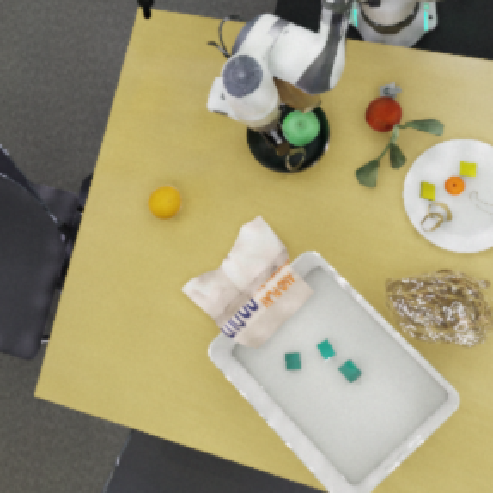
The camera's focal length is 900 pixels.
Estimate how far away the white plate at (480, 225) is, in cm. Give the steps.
Actual span ≈ 22.6 cm
Opposite edges: (463, 139), (463, 252)
Apparent span = 252 - 139 = 113 px
Depth = focal length · actual span / apparent span = 900 · 22.6 / 113 = 180.0 cm
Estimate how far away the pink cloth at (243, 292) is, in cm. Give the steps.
Actual span ≈ 20.9 cm
Opposite edges: (214, 322), (286, 250)
Apparent span = √((286 - 214)² + (322 - 250)²) = 102 px
Depth = focal length · actual span / apparent span = 900 · 20.9 / 102 = 184.4 cm
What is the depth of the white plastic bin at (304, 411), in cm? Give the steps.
Actual span ≈ 35.2 cm
Opposite edges: (280, 328), (408, 456)
Apparent span = √((408 - 280)² + (456 - 328)²) = 181 px
Depth = focal length · actual span / apparent span = 900 · 35.2 / 181 = 175.0 cm
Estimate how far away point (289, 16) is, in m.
2.072
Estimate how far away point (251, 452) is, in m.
1.821
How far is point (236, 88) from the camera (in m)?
1.504
